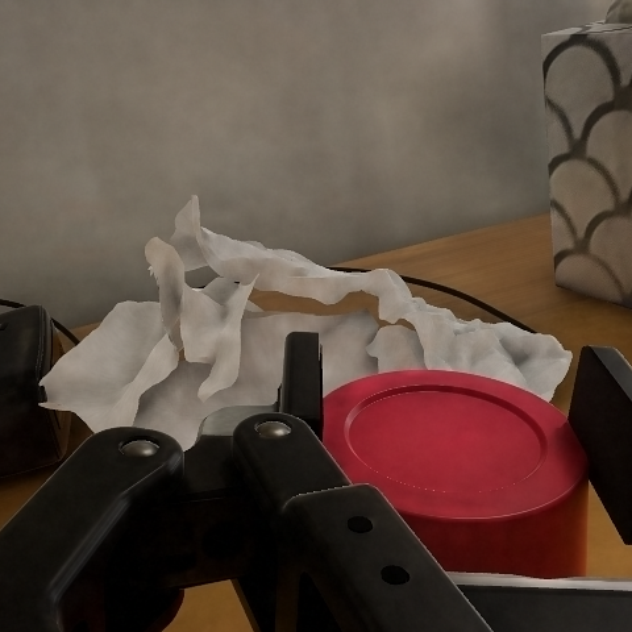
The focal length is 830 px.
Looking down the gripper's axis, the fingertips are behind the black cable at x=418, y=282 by 273 millimetres.
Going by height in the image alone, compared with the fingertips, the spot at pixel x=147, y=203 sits higher.
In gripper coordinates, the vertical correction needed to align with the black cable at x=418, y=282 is 77 millimetres down.
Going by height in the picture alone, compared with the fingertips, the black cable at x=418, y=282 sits higher.
